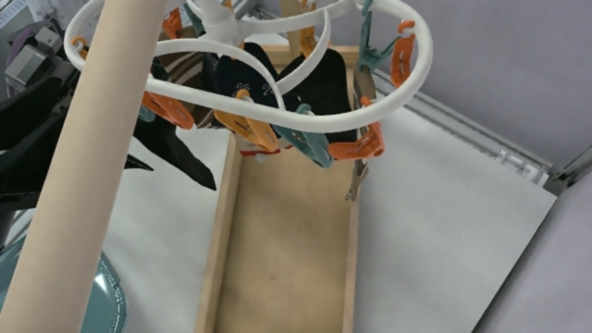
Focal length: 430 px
Operator: Can you tell how far the white clip hanger at pixel (242, 108) is from the camera? Roughly is fine.
Robot: About 27 centimetres.
Operator: Can you tell how far the spot at pixel (498, 219) is from the camera? Roughly is fine.
Robot: About 71 centimetres.
Operator: Can you tell how far the spot at pixel (123, 230) is from the camera? Roughly is fine.
Robot: About 79 centimetres.
Operator: Can you tell how far the spot at pixel (384, 280) is from the camera? Roughly is fine.
Robot: About 70 centimetres.
Operator: Can you tell how far the spot at pixel (400, 329) is from the camera? Roughly is fine.
Robot: About 67 centimetres.
Operator: Can you tell how far the spot at pixel (228, 122) is from the camera? Roughly is fine.
Robot: About 33 centimetres.
Operator: Report the depth value at the spot at pixel (61, 6). Roughly is fine.
Robot: About 59 centimetres.
